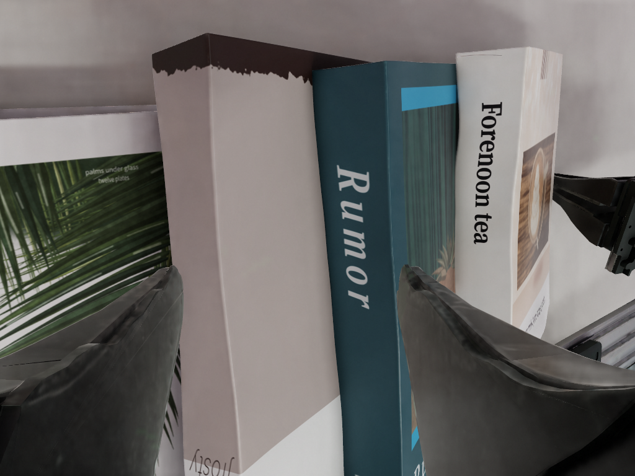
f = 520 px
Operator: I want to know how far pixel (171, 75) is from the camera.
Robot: ~20.7 cm
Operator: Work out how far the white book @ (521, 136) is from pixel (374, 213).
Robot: ~11.8 cm
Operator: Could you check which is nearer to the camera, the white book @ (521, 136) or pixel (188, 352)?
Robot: Pixel (188, 352)
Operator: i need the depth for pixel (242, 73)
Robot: ~21.1 cm
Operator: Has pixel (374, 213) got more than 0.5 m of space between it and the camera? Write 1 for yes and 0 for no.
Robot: 0
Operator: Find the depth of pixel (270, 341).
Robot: ~24.7 cm
